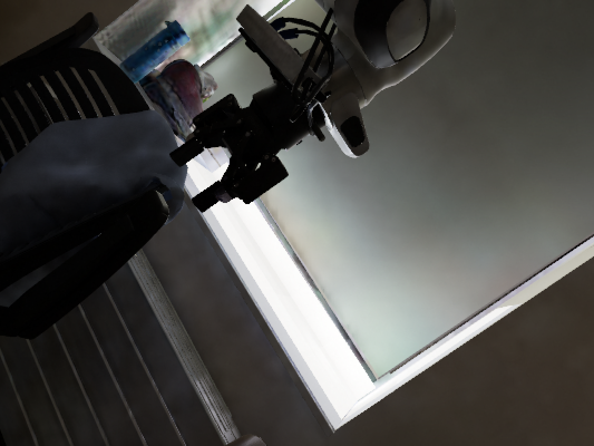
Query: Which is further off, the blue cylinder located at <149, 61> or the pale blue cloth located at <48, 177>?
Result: The blue cylinder
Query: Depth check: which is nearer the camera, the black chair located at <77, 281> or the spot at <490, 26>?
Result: The black chair located at <77, 281>
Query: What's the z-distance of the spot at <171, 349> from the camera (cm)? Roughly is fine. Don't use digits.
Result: One hundred one centimetres
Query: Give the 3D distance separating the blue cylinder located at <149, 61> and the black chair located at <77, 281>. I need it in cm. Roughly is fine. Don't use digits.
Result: One hundred five centimetres
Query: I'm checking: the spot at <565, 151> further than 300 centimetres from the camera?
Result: No
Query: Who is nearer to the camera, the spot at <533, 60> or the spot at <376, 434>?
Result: The spot at <376, 434>
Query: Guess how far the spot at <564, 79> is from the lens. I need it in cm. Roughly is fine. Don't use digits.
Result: One hundred forty-two centimetres
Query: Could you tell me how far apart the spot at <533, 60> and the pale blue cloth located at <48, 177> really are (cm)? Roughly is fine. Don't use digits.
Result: One hundred thirty-nine centimetres
